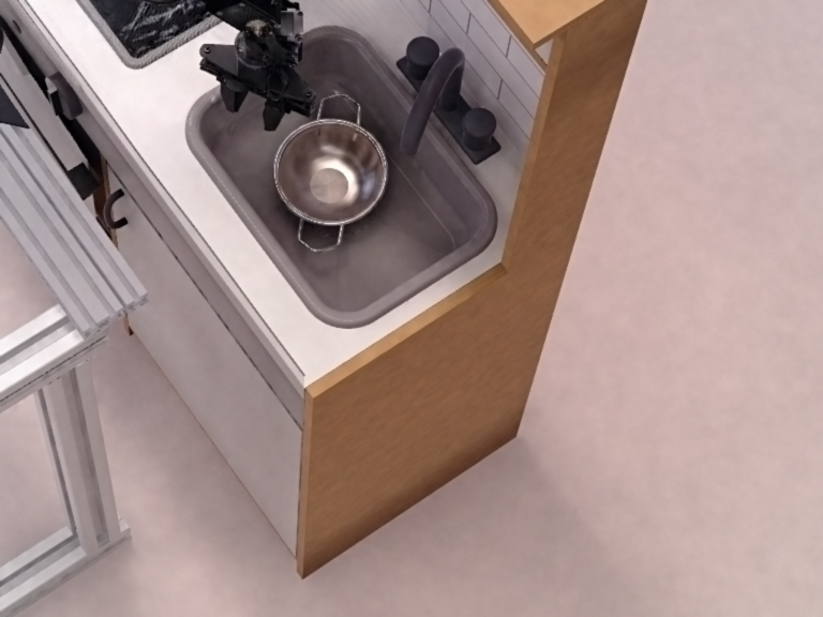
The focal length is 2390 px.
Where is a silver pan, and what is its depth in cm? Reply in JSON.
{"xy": [344, 182], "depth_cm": 203.8}
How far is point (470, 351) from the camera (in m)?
2.086
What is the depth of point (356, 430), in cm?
206.3
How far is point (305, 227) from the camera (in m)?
2.022
